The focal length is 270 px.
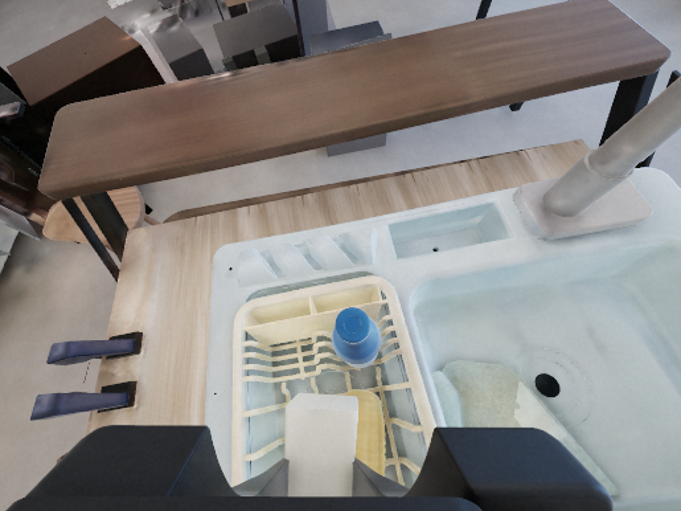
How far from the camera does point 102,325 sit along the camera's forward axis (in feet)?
3.33

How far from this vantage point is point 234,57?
1.16 m

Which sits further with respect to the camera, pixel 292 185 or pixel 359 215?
pixel 292 185

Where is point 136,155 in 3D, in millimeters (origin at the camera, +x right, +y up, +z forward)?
(-229, 112, 283)

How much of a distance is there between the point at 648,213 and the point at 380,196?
0.23 meters

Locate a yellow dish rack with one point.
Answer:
(259, 322)

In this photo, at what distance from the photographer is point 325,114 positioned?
291mm

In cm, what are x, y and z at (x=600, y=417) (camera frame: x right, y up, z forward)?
(20.0, -12.5, 22.2)

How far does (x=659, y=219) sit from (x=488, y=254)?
13.6 centimetres

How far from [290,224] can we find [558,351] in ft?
0.98

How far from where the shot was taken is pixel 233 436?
0.17m

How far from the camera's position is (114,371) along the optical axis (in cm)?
27.5

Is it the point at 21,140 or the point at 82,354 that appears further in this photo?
the point at 21,140

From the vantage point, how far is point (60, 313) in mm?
1044

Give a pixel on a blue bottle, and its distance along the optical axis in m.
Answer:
[362,334], 0.128 m

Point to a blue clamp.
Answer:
(113, 351)

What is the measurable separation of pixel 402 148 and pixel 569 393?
1263mm

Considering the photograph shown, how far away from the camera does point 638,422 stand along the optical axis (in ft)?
0.72

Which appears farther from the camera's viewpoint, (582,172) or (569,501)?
(582,172)

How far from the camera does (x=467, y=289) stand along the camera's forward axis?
245 millimetres
